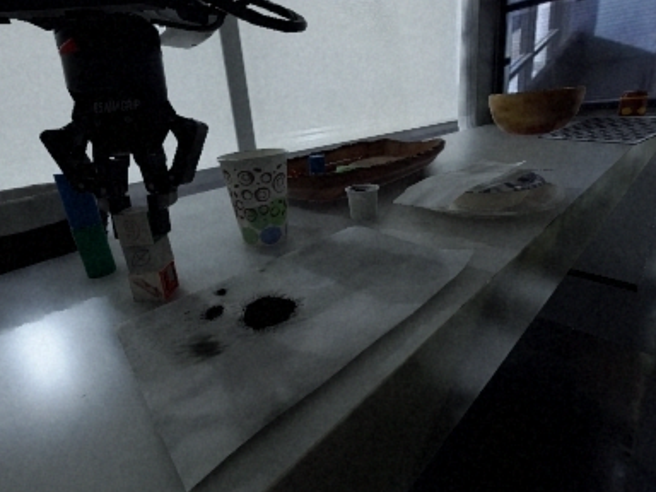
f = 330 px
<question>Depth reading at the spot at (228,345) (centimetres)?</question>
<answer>25.3</answer>
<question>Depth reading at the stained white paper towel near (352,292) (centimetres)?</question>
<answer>30.1</answer>
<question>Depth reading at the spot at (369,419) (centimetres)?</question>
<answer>21.1</answer>
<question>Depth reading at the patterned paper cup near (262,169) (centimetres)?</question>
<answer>37.2</answer>
